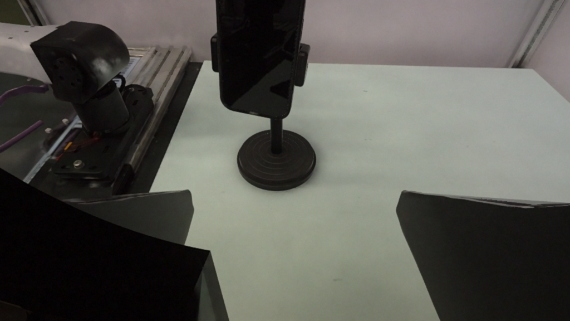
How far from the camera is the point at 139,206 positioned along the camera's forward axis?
84mm

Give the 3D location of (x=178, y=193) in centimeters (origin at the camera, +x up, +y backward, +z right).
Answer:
(-1.2, -11.2, -3.9)

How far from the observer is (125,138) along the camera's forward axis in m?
0.443

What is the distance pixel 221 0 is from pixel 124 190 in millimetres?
296

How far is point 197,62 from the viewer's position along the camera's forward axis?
2.267ft

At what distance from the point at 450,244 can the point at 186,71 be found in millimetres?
664

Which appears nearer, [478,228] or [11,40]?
[478,228]

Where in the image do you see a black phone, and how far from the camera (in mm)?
(248, 67), 297 mm

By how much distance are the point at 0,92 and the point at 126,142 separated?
1.086 ft

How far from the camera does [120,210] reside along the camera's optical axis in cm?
7.5

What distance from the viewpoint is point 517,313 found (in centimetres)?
6.6

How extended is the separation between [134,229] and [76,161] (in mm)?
387

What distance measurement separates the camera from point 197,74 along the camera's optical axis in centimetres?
65.3

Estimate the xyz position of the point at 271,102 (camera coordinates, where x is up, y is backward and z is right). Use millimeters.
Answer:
(60, -317, -14)

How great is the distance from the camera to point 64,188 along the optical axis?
1.329 feet

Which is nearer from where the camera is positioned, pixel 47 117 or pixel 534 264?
pixel 534 264

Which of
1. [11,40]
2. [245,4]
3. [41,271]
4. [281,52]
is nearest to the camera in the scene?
[41,271]

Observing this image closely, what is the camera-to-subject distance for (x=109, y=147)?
424 millimetres
